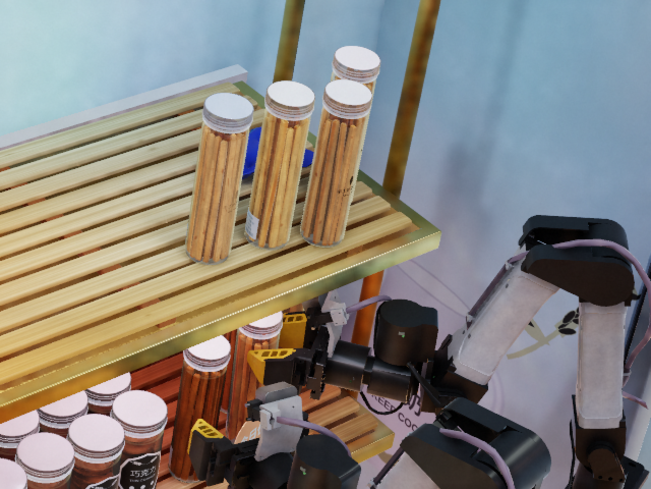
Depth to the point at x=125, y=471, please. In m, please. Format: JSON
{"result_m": 2.37}
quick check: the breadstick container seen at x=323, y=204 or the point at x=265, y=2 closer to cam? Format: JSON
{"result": "breadstick container seen at x=323, y=204"}
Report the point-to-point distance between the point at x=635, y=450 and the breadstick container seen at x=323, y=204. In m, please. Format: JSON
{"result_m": 0.70}
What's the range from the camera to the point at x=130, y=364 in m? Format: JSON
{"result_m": 2.17}
